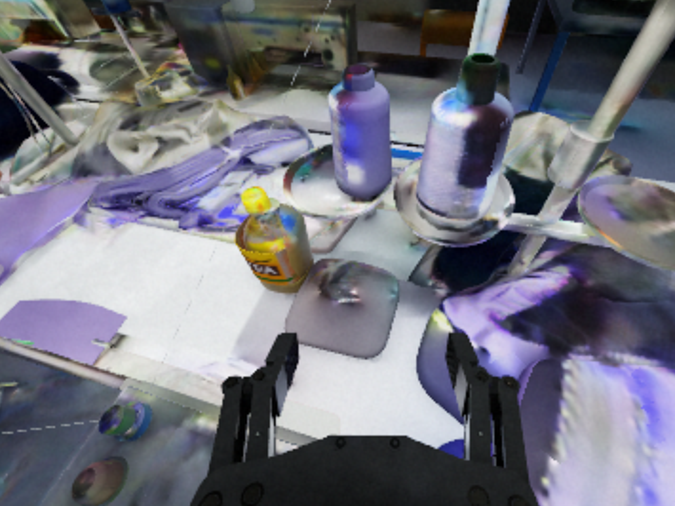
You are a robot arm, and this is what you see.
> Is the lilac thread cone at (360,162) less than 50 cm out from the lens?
Yes.
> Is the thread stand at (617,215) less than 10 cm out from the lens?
No.
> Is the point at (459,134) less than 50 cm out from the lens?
Yes.
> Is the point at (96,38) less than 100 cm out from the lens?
No.
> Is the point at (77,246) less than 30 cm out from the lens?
No.
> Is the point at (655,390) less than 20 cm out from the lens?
No.
